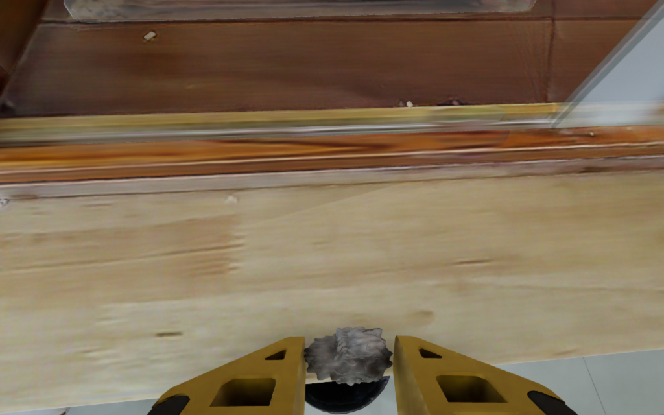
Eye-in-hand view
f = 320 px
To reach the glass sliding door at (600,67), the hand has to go right.
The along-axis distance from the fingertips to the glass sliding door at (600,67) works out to 2.8 in.
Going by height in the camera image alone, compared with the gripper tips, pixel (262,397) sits lower.
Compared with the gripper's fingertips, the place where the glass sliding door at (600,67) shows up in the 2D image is higher.
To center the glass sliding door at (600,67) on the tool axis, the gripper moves 3.9 in right and 2.8 in up.
